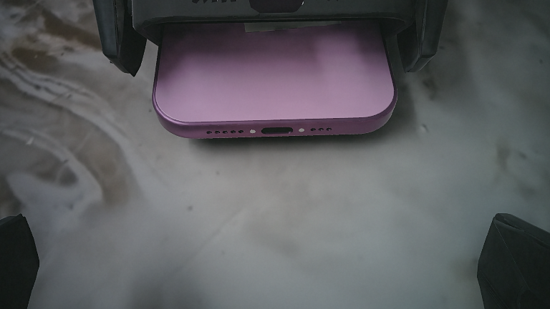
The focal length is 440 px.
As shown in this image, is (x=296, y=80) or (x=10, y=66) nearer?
(x=296, y=80)

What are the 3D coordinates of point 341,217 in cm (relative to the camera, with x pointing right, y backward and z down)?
(1.9, -12.5, 1.8)

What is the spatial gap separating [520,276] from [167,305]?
3.24 inches

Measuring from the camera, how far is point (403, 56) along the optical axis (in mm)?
130

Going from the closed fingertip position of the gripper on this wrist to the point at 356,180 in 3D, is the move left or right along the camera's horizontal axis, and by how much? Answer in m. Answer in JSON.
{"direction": "right", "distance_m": 0.028}

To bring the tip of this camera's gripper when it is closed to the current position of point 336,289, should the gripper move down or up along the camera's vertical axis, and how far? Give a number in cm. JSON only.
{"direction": "down", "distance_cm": 1.7}

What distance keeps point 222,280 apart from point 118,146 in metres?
0.055

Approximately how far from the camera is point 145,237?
0.405 ft

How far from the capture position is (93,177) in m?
0.133

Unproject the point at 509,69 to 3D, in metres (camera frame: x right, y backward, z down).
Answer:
(0.079, -0.148, -0.029)

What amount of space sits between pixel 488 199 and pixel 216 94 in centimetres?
8.4

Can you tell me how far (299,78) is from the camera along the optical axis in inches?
5.10

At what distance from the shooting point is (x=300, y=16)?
0.106 metres

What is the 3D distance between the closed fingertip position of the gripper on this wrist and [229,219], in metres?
0.038

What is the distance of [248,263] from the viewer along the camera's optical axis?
4.70 inches

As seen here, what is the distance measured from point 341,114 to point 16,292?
0.087 meters

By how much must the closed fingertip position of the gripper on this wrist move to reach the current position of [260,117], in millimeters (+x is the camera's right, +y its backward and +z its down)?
(0, -33, -28)

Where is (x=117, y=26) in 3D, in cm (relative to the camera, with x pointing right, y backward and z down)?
(-4.0, -11.2, -3.3)

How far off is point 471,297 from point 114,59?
0.111m

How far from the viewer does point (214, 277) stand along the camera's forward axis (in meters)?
0.118

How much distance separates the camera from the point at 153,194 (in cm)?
13.0

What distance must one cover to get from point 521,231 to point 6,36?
17.5cm

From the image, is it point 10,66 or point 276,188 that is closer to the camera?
point 276,188

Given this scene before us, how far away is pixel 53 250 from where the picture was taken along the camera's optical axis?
12.3 centimetres
